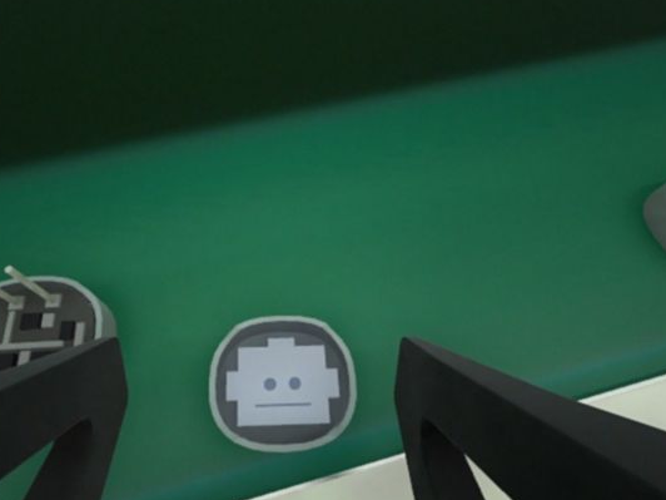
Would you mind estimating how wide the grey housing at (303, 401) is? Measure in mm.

29

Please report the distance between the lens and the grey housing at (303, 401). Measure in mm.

85

